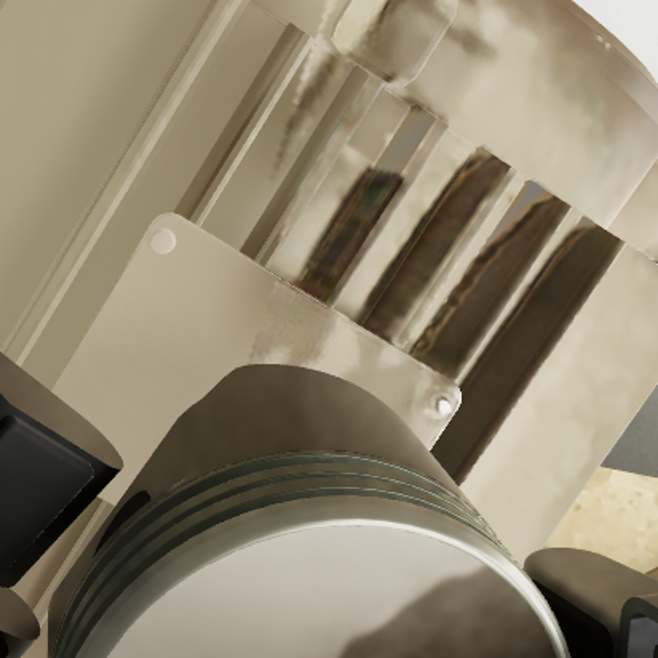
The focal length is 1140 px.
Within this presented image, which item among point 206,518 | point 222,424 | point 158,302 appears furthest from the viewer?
point 158,302

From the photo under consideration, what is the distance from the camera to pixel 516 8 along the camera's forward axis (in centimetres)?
23.1

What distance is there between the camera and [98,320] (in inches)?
8.64

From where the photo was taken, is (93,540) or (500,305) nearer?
(93,540)

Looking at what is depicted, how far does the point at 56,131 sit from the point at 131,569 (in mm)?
130

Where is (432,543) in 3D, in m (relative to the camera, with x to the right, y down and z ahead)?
(0.012, 0.026, 0.139)

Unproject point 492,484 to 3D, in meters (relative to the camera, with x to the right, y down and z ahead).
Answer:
(0.039, 0.037, 0.272)

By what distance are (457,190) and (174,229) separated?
2.43 inches

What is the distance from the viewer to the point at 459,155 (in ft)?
0.790

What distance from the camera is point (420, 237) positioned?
244 mm

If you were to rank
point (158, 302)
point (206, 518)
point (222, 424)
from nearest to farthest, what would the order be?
point (206, 518)
point (222, 424)
point (158, 302)

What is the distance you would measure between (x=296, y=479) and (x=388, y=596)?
1.8cm

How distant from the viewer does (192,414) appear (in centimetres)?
16.9

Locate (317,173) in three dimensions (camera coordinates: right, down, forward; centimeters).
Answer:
(-0.2, -3.0, 22.1)

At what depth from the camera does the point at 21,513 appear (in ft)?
0.492

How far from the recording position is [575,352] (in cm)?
26.6

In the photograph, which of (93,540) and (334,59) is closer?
(93,540)

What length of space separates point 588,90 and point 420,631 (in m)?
0.142

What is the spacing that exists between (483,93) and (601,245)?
0.041m

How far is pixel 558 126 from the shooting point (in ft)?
0.804

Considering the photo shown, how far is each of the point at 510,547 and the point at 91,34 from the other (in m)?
0.153

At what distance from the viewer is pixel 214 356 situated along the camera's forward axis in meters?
0.224

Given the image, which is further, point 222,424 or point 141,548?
point 222,424
